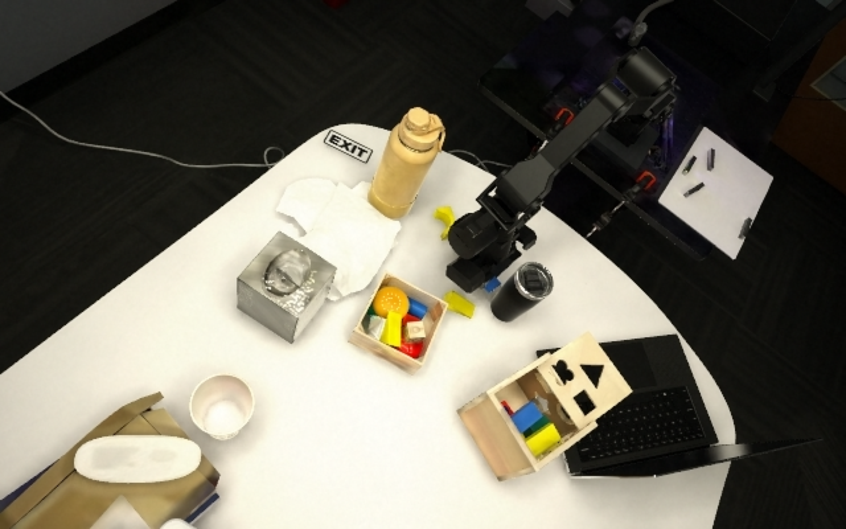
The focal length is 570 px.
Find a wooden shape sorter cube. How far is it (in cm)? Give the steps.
Location: (500, 434)
Edges: (480, 450), (614, 367)
Apparent span = sqrt((614 - 480)^2 + (450 - 367)^2) = 158 px
True span: about 27.3 cm
Depth = focal length * true span / apparent span = 570 * 27.3 / 158 = 98.5 cm
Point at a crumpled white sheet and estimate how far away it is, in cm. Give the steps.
Location: (349, 222)
Edges: (319, 216), (380, 265)
Apparent span = sqrt((380 - 319)^2 + (265 - 216)^2) = 78 px
True span: about 14.5 cm
Depth = focal length * true span / apparent span = 570 * 14.5 / 78 = 106.0 cm
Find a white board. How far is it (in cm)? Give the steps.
Location: (746, 185)
Edges: (680, 164), (754, 219)
Apparent span = sqrt((754 - 680)^2 + (219 - 164)^2) = 92 px
True span: about 19.5 cm
Depth = focal length * true span / apparent span = 570 * 19.5 / 92 = 120.8 cm
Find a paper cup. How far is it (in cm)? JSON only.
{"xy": [218, 417], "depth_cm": 89.2}
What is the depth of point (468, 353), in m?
1.071
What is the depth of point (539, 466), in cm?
86.3
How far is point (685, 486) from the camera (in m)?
1.078
